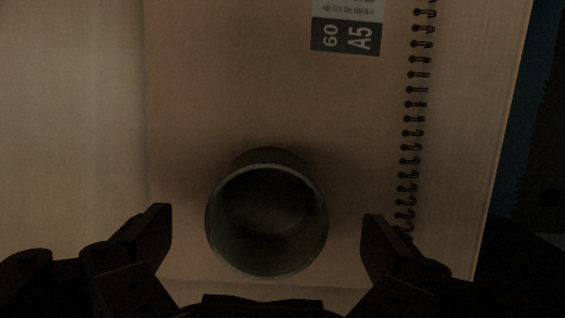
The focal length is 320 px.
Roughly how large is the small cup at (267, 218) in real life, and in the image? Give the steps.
Actual size ≈ 6.1 cm
Opposite edges: (235, 271), (303, 161)
Size in the image = sqrt((303 - 235)^2 + (271 - 161)^2) = 129 px
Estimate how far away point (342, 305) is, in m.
0.210
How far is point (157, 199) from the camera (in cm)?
18.8
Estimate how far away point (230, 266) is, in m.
0.149
